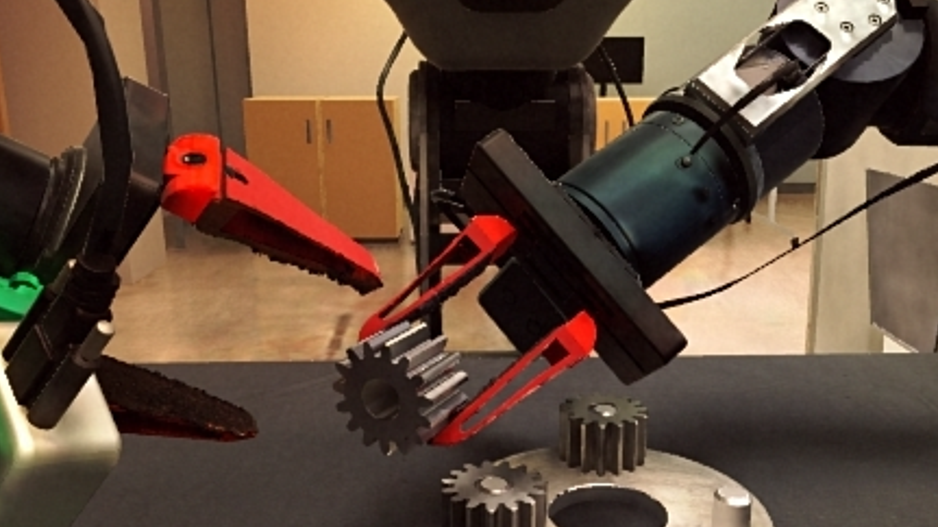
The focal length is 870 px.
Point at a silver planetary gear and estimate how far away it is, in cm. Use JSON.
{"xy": [384, 401], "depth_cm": 31.4}
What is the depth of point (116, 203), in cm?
17.2
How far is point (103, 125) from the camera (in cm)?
16.8
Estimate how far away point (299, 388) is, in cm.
53.4
